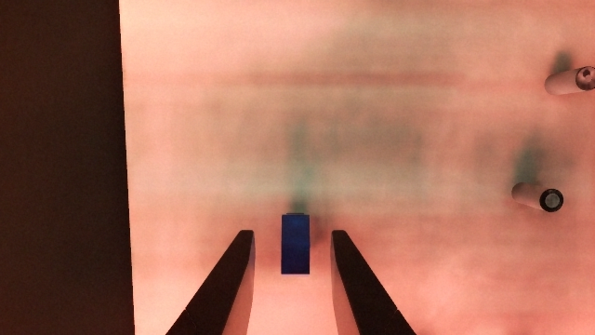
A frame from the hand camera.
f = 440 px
Q1. Quick sanity check: is the surface at (x=68, y=75) closer than 20 centimeters to the end effector tips?
A1. yes

Q2. Quick sanity check: is the surface at (x=352, y=93) closer than 3.3 centimeters to the end effector tips?
A2. no

Q3. Quick sanity check: is the surface at (x=310, y=255) closer than 6 centimeters to the end effector tips?
A3. yes

